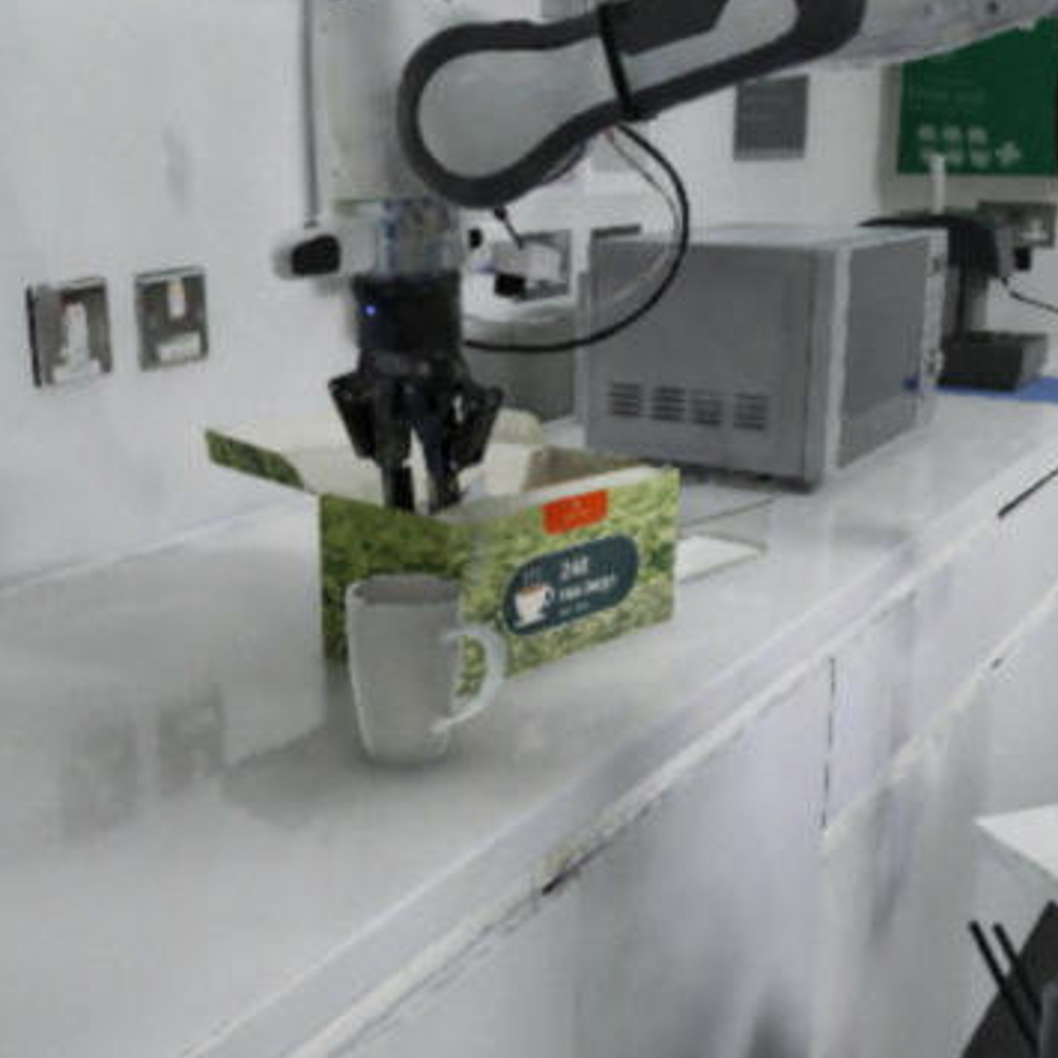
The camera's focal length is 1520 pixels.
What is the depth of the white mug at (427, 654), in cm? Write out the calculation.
Actual size ≈ 11.1 cm
Endpoints: (422, 575), (434, 756)
Apparent size = sqrt((434 - 422)^2 + (756 - 575)^2) = 181 px
Depth = focal length * actual size / apparent size = 1520 * 11.1 / 181 = 93.2 cm
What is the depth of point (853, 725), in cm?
135.1
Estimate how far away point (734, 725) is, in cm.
116.0
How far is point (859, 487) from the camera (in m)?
1.638
